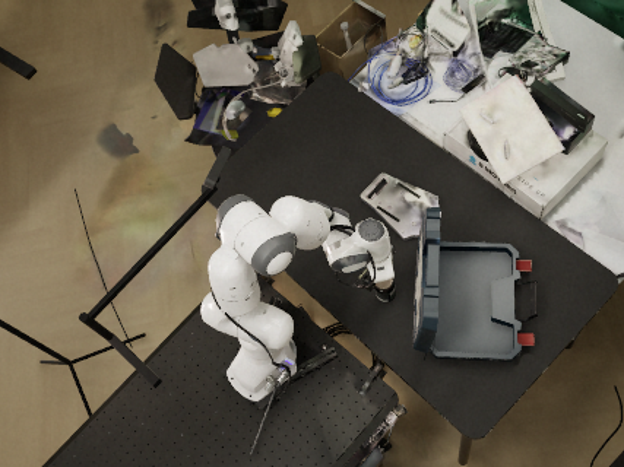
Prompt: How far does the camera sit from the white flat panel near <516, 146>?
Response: Roughly 7.8 feet.

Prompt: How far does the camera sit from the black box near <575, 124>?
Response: Roughly 7.7 feet.

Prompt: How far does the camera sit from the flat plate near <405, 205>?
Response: Roughly 8.2 feet.

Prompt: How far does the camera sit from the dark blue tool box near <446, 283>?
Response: Roughly 7.8 feet.

